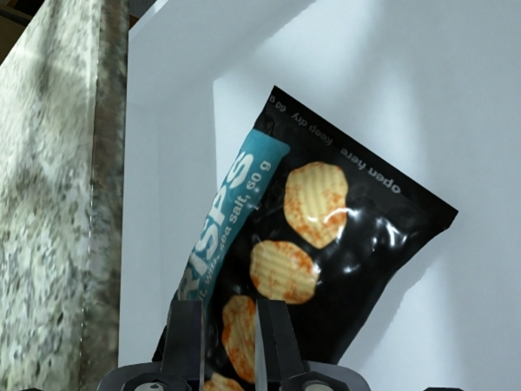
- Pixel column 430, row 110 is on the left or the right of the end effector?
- My answer: right.
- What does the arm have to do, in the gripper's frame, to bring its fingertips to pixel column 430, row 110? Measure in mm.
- It's 118 millimetres right, 47 millimetres up and 180 millimetres forward in the gripper's frame.
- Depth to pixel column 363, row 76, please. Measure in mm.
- 348 millimetres from the camera.
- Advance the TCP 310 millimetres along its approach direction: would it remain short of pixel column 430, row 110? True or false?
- false
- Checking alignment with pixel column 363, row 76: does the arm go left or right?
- Confirmed: right.
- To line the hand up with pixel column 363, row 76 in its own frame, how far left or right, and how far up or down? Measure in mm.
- To line the gripper up with pixel column 363, row 76 in its own frame, it should move 93 millimetres right and 66 millimetres up.
